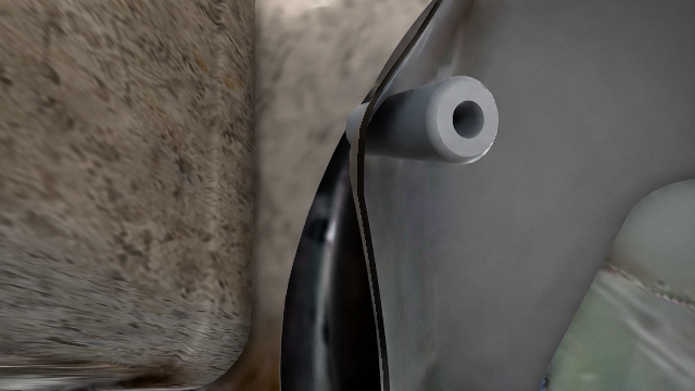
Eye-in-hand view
**What's the depth of the surface at x=616, y=133 in this frame?**
Looks like 0.217 meters.

**is the surface at x=39, y=331 further away than 0.3 meters from cam**
No.

**For this image, determine the depth of the surface at x=620, y=7.**
It's 0.189 meters away.

**Which object has the greater depth, the surface at x=408, y=365 or the surface at x=640, y=66?**
the surface at x=640, y=66

**From where this photo was taken, how far away is the surface at x=209, y=19?**
The depth is 0.407 meters.

**how far is it the surface at x=640, y=66 to the surface at x=209, y=19**
Close to 0.308 meters.

**How far does the camera sit from the surface at x=110, y=165?**
The surface at x=110, y=165 sits about 0.274 meters away.

